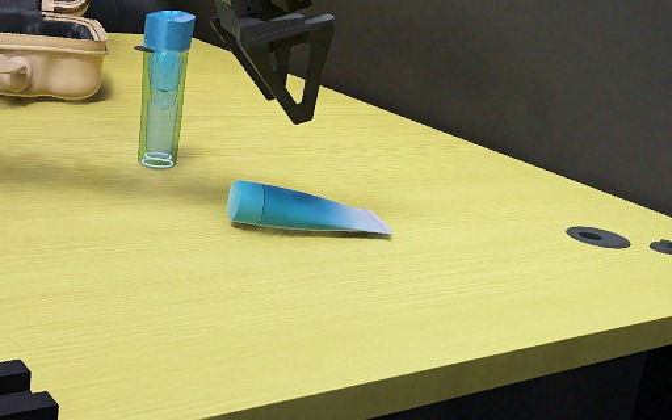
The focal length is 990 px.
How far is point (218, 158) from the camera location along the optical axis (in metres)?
0.97

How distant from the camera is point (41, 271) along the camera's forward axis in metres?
0.63

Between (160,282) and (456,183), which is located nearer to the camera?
(160,282)

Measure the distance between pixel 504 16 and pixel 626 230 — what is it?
0.30m

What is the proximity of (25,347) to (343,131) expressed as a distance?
0.68 meters

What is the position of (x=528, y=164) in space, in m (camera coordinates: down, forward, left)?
(-0.052, 1.137, -0.221)

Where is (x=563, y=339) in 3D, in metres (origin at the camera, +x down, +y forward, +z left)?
(0.085, 0.648, -0.149)

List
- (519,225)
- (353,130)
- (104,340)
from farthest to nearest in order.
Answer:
(353,130)
(519,225)
(104,340)

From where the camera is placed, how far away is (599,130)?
1040 millimetres

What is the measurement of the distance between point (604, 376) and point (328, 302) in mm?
540

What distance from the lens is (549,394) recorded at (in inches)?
45.19

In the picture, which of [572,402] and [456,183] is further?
[572,402]

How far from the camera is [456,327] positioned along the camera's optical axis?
0.64 meters

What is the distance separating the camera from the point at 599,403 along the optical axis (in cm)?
109.2

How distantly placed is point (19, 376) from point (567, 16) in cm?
73.9

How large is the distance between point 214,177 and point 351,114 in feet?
1.33

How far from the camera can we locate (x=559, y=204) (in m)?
0.98

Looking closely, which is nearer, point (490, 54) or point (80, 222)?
point (80, 222)

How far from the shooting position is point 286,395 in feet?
1.70

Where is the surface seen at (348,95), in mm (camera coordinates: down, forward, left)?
(-162, 1398, -18)

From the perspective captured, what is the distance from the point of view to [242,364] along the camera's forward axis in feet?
1.79

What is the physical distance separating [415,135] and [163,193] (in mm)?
450

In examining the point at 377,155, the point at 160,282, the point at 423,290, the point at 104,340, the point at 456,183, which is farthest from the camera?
the point at 377,155
